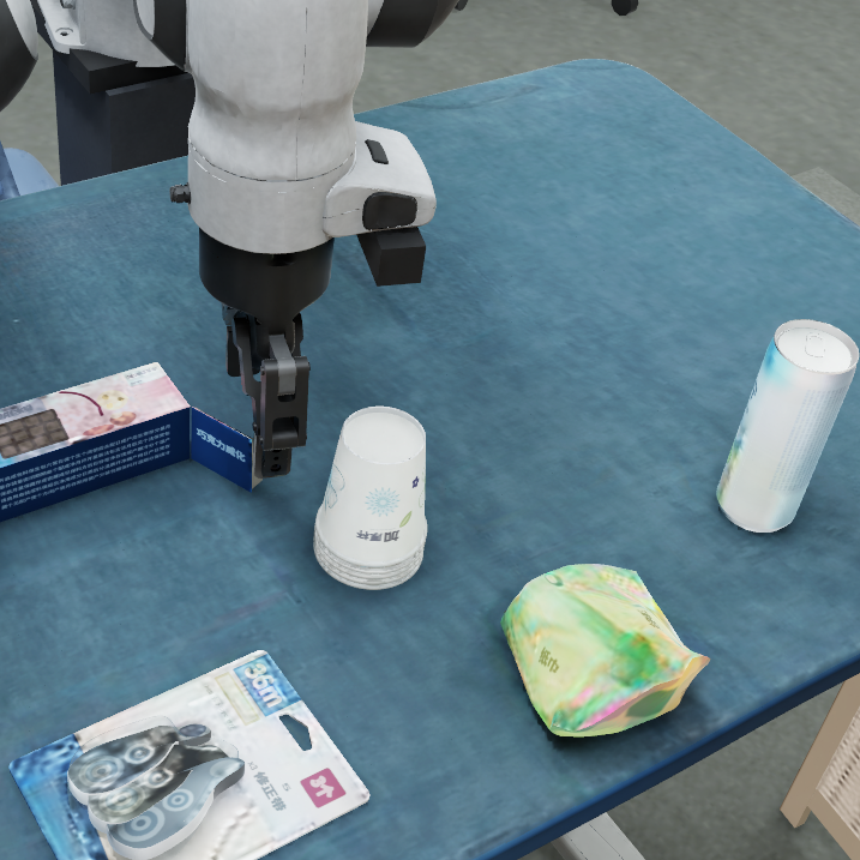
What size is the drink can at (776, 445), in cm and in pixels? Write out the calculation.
Real size ≈ 15.2 cm
Endpoints: (743, 528), (826, 322)
Apparent size = sqrt((826 - 743)^2 + (528 - 322)^2) = 222 px
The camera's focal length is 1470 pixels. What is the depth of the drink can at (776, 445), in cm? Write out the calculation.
Depth = focal length * real size / apparent size = 1470 * 15.2 / 222 = 100.6 cm
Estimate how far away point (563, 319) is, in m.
1.164
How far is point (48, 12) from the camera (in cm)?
141.2
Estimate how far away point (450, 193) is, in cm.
128.3
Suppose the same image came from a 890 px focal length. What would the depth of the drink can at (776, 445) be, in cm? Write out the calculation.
Depth = focal length * real size / apparent size = 890 * 15.2 / 222 = 60.9 cm
